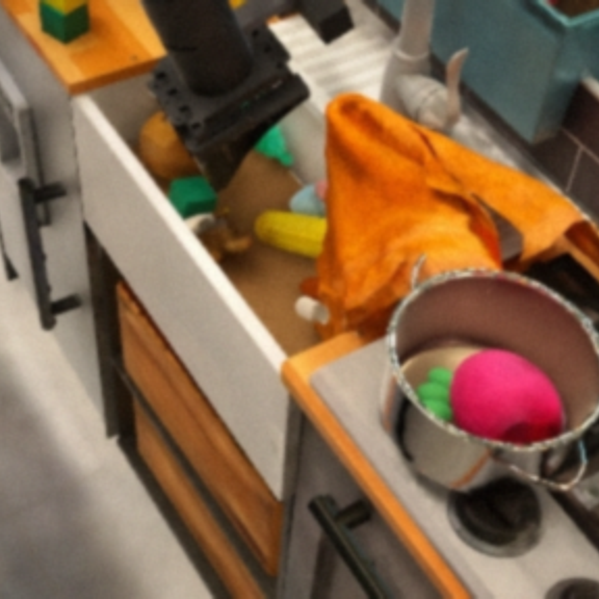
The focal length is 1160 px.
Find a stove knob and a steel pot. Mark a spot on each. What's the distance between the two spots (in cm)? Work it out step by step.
Stove knob: at (493, 518), depth ≈ 67.4 cm
Steel pot: at (439, 313), depth ≈ 71.9 cm
Gap across the image ≈ 12.2 cm
Depth gap = 71.9 − 67.4 = 4.5 cm
Straight-line distance = √(gap across the image² + depth gap²) = √(12.2² + 4.5²) = 13.0 cm
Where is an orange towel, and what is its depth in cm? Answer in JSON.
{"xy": [400, 211], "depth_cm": 73.8}
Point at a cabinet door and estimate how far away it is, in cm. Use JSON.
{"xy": [73, 288], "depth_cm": 122.0}
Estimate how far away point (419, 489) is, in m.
0.70
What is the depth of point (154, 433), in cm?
122.5
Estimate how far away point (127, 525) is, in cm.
132.4
